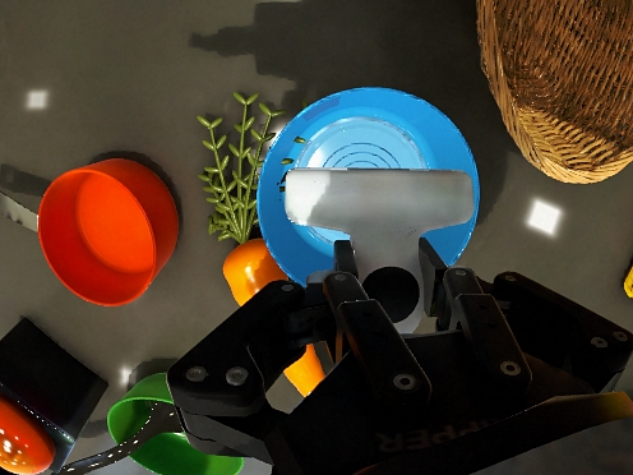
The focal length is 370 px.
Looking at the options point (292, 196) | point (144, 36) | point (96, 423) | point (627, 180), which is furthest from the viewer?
point (96, 423)

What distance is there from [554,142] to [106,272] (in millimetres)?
313

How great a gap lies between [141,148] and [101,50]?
75 mm

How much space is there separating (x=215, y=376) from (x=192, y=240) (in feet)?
0.57

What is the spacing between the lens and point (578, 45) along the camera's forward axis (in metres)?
0.19

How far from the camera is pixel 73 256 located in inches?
8.47

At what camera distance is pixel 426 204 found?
0.15 m

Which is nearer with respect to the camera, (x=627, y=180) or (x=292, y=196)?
(x=292, y=196)

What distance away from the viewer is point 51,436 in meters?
0.21

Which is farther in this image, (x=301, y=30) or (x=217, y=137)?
(x=217, y=137)

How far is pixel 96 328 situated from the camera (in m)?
0.26

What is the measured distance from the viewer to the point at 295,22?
191 millimetres

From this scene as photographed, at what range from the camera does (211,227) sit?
0.23 metres

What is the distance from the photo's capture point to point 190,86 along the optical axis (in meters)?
0.20

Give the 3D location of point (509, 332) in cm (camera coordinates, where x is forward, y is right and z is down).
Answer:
(8.4, 5.0, 2.5)

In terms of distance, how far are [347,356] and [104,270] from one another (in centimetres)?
21.5

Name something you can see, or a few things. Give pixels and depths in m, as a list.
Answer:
- black spoon (167,422): 0.274 m
- white clip (332,198): 0.154 m
- wicker basket (527,96): 0.198 m
- push button (36,402): 0.211 m
- orange carrot (239,266): 0.203 m
- orange-red round container (121,225): 0.230 m

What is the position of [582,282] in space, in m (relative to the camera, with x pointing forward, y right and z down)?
(0.259, 0.233, 0.040)
